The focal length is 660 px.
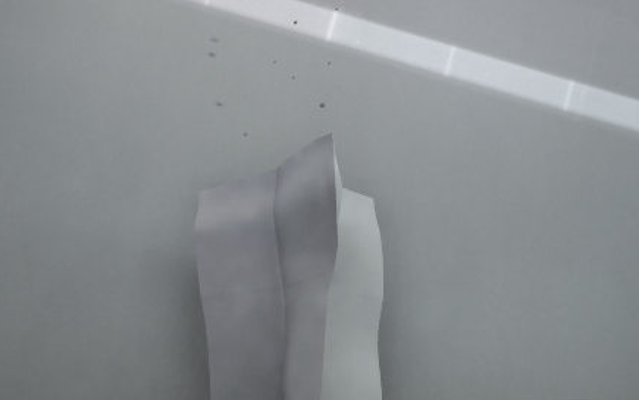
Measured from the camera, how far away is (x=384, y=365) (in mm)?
225

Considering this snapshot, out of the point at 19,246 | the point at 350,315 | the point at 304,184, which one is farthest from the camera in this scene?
the point at 19,246

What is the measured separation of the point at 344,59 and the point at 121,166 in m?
0.09

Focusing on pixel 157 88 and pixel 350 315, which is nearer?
pixel 350 315

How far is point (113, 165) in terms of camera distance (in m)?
0.23

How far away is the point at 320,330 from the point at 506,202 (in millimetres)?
116

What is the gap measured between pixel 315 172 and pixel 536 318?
0.12 meters

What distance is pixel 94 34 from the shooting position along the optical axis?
0.24 meters

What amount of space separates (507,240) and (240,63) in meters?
0.11

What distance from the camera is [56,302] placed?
225mm

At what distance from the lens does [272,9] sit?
0.24m

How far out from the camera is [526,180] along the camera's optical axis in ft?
0.77

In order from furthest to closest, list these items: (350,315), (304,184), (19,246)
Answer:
(19,246), (350,315), (304,184)

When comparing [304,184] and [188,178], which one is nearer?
[304,184]

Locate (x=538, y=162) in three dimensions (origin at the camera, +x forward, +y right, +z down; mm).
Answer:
(234, 78, -13)

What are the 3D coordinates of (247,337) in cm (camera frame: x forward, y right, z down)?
(17.3, -1.9, 3.6)

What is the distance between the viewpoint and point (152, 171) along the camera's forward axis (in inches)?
9.08

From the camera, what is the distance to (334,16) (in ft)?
0.78

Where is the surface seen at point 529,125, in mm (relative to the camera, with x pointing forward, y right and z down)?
(236, 75, -27)

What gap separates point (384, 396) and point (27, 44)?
0.17 metres

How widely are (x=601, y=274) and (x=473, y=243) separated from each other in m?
0.05

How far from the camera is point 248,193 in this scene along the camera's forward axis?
7.05 inches

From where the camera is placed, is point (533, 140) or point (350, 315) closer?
point (350, 315)
